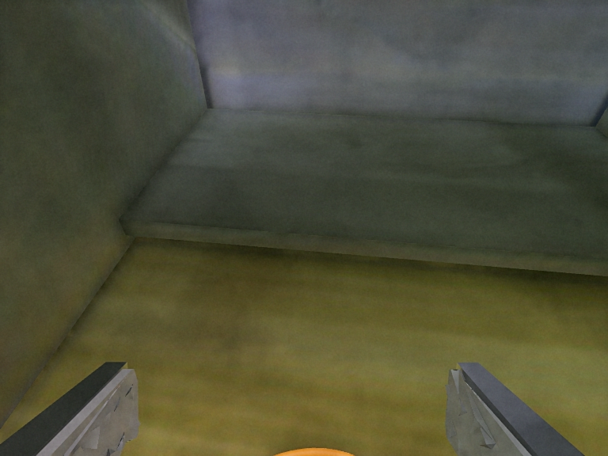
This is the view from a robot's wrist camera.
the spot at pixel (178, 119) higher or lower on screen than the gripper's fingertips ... higher
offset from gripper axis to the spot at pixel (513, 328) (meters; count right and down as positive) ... 0.10, 0.02
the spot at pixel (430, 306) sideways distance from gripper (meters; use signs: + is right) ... 0.06
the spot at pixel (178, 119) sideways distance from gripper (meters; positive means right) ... -0.08
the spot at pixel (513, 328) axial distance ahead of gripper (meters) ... 0.08
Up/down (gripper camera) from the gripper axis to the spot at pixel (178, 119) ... up
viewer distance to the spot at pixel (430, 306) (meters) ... 0.17
